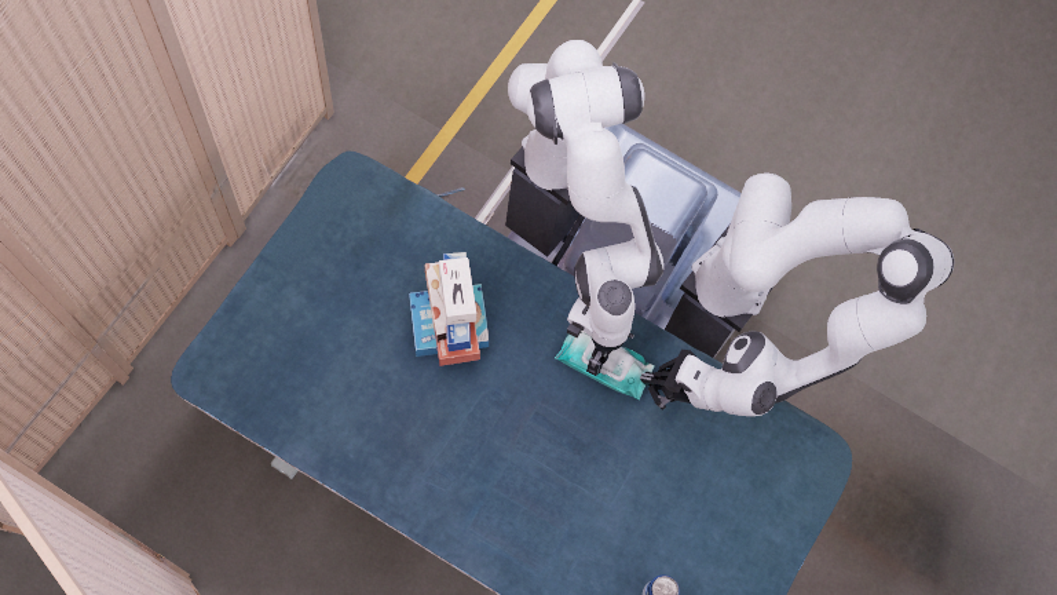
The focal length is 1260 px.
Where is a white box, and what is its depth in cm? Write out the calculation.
Location: (454, 273)
Endpoints: (452, 259), (462, 323)
Apparent size = sqrt((462 - 452)^2 + (323 - 259)^2) = 65 px
Actual size ≈ 13.8 cm
Depth = focal length * actual size / apparent size = 1260 * 13.8 / 65 = 267.5 cm
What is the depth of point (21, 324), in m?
2.804
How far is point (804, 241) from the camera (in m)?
2.499
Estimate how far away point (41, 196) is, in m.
2.572
